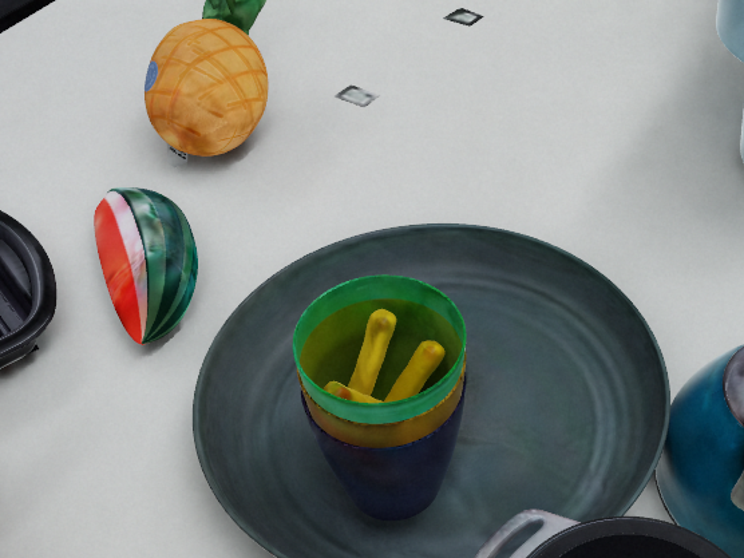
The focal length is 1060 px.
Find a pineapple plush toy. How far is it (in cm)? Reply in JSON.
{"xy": [218, 109], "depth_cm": 70.1}
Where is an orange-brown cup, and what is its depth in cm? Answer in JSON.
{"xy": [428, 419], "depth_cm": 46.6}
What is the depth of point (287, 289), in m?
0.621
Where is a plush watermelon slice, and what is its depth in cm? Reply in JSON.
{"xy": [157, 289], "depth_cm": 60.9}
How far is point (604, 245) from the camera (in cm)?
69.0
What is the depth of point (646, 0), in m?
0.902
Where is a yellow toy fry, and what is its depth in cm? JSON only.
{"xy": [430, 353], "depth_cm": 49.3}
